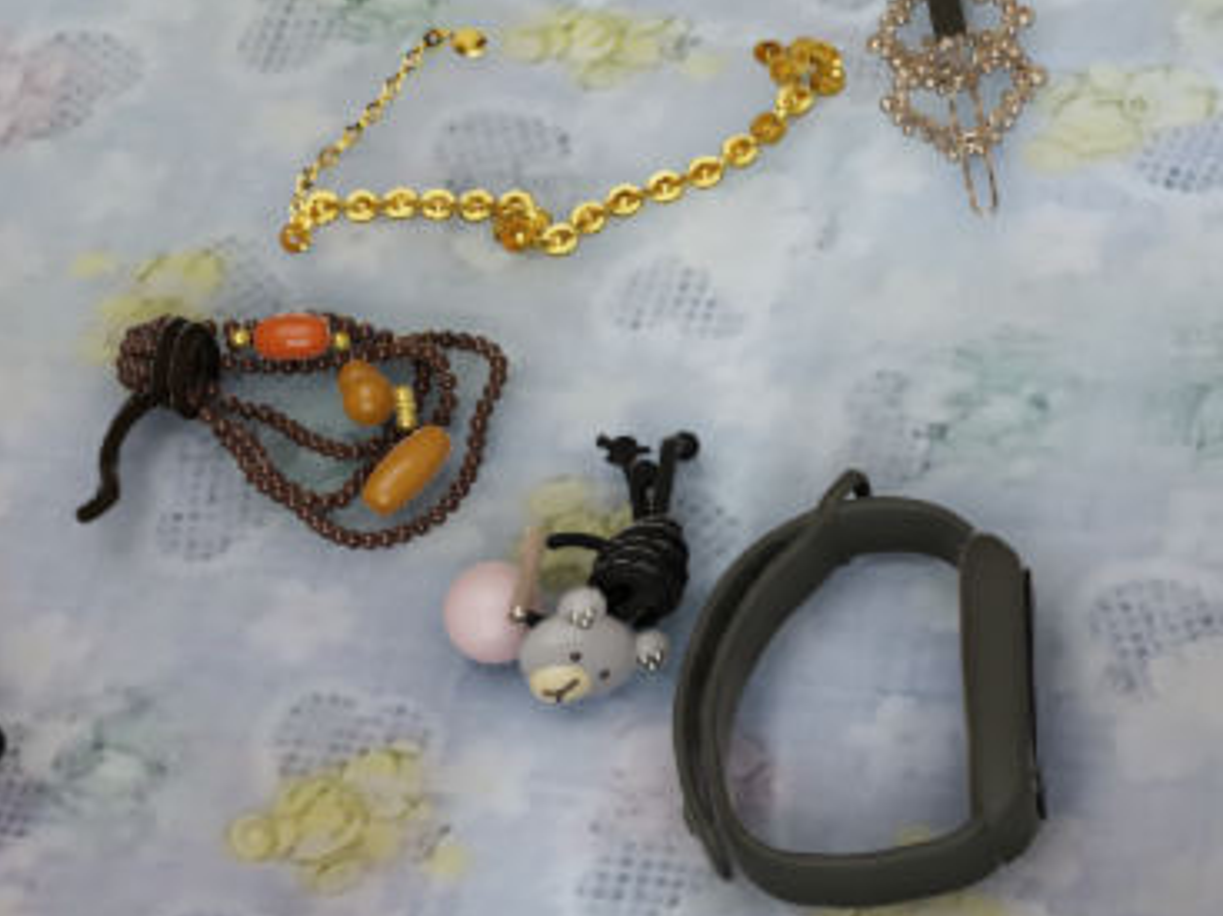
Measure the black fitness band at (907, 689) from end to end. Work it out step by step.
True size ≈ 5.5 cm
Edges: (676, 689), (1042, 689)
Size in pixels = 1042 - 676 = 366 px
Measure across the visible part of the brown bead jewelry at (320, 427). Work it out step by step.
True size ≈ 6.0 cm
Edges: (120, 408), (485, 443)
Size in pixels = √((485 - 120)² + (443 - 408)²) = 367 px
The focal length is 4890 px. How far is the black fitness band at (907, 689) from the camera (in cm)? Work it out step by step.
Distance = focal length × true size / size in pixels = 4890 × 5.5 / 366 = 73.5 cm
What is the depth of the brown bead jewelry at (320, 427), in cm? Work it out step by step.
Distance = focal length × true size / size in pixels = 4890 × 6.0 / 367 = 79.9 cm
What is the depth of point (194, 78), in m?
0.851
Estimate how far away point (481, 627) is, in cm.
75.4
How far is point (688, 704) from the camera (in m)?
0.738
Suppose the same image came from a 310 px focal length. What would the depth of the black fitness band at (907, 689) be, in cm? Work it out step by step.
Distance = focal length × true size / size in pixels = 310 × 5.5 / 366 = 4.7 cm
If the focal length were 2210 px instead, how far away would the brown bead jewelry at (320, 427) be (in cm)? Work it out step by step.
Distance = focal length × true size / size in pixels = 2210 × 6.0 / 367 = 36.1 cm
